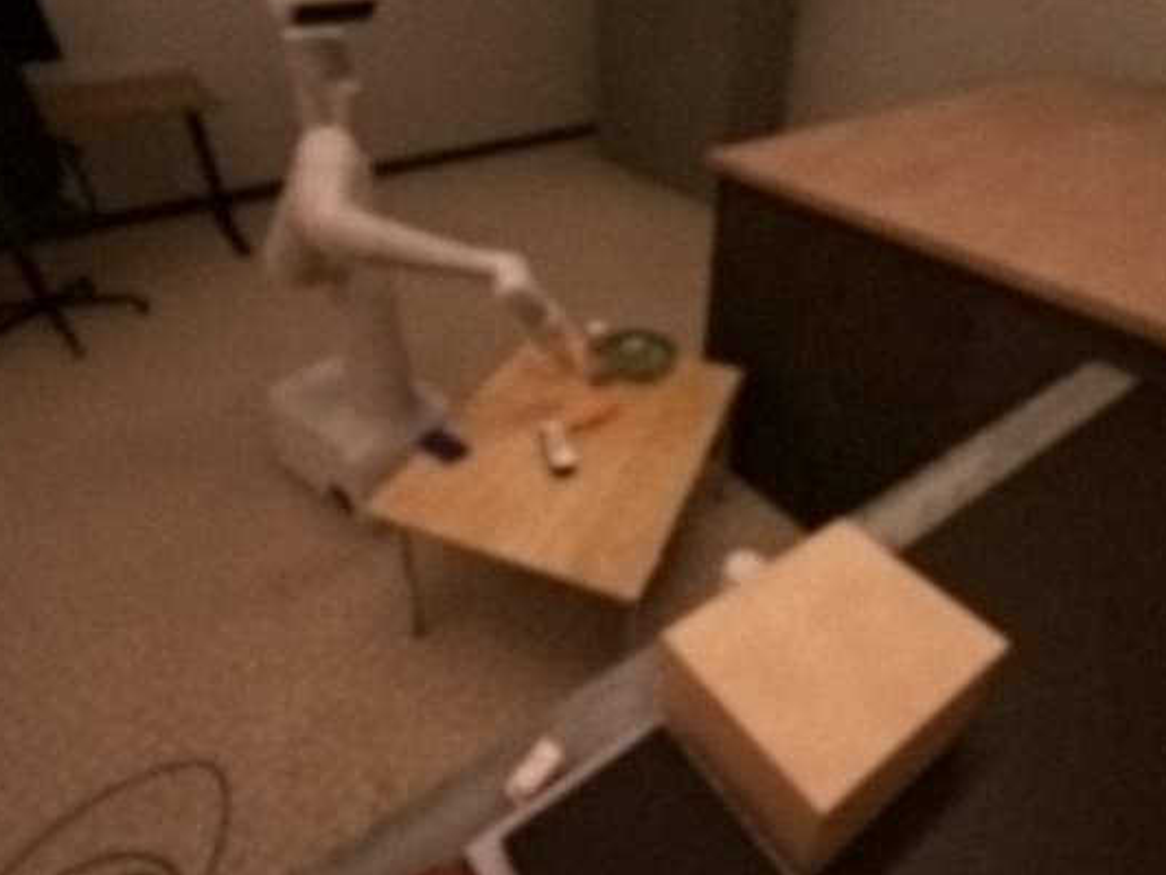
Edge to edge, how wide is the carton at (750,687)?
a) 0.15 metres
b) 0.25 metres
b) 0.25 metres
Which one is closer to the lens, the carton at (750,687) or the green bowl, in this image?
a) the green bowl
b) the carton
b) the carton
